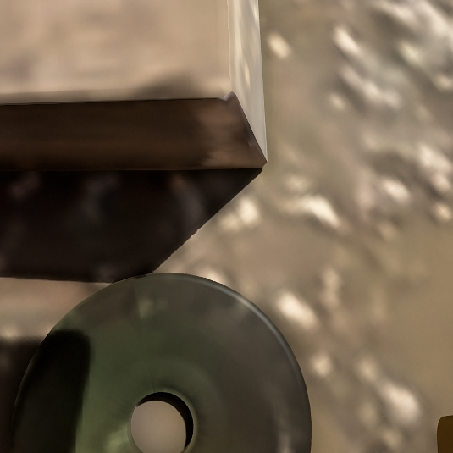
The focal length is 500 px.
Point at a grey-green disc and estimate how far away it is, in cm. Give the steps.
Position in the image: (90, 440)
Edge pixels: (20, 385), (305, 385)
Size in the image = 305 - 20 = 285 px
Actual size ≈ 7.1 cm
Depth = focal length * actual size / size in the image = 500 * 7.1 / 285 = 12.5 cm
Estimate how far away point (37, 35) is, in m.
0.09
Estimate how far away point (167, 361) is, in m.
0.12
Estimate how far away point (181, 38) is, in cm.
9.2
